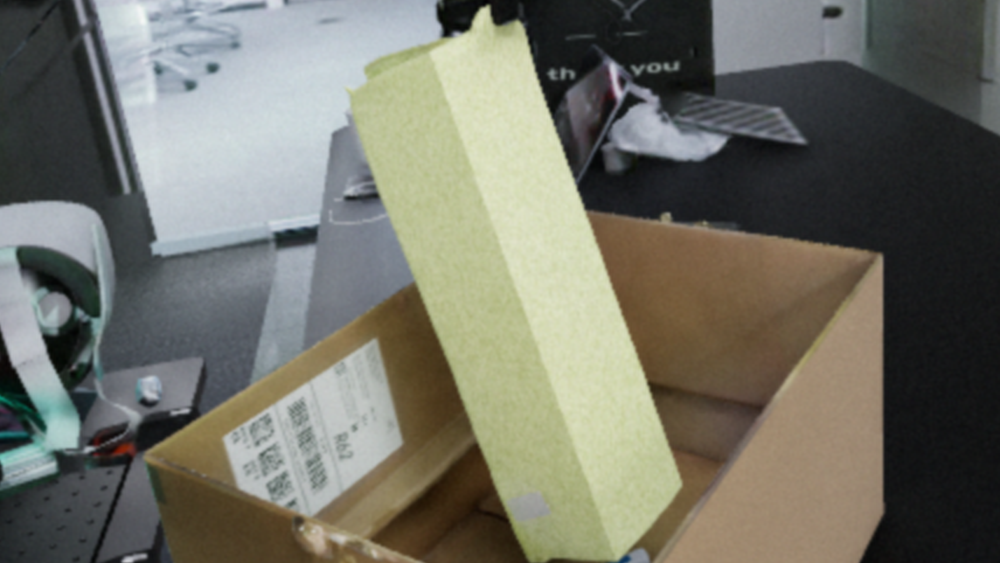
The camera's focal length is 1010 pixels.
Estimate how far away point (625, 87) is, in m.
1.723
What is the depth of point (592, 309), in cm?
70.4
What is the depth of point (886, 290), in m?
1.332
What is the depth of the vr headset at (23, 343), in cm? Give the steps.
True size ≈ 24.5 cm
Endpoints: (0, 208), (40, 443)
Apparent size = √((40 − 0)² + (443 − 208)²) = 238 px
Distance from the camera = focal length × true size ÷ apparent size = 1010 × 24.5 ÷ 238 = 104.0 cm
